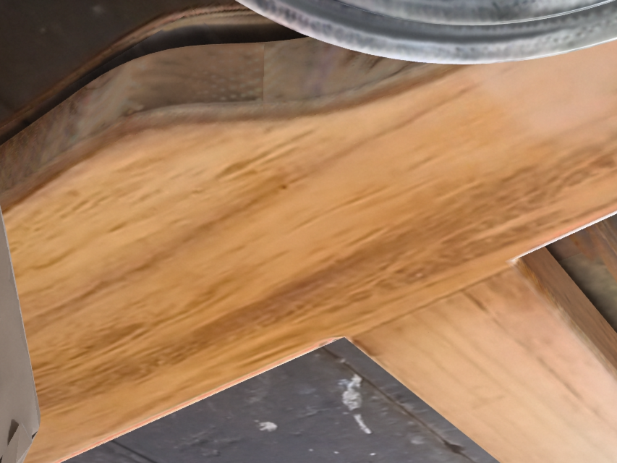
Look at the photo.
What's the as-the-crow-flies distance from the surface at column 238, row 288 to the surface at column 353, row 420?
=> My estimate is 18.7 cm.
please estimate depth for the surface at column 353, row 420
=> Roughly 46.1 cm.
Can you tell how far the surface at column 558, row 294 is from the camera?
=> 31.7 cm from the camera.
Camera distance of the surface at column 340, row 315?
=> About 31.1 cm.
What's the distance from my viewpoint to the surface at column 238, row 288?
=> 29.9 cm from the camera.
depth of the surface at column 380, row 299
=> I'd estimate 30.5 cm.
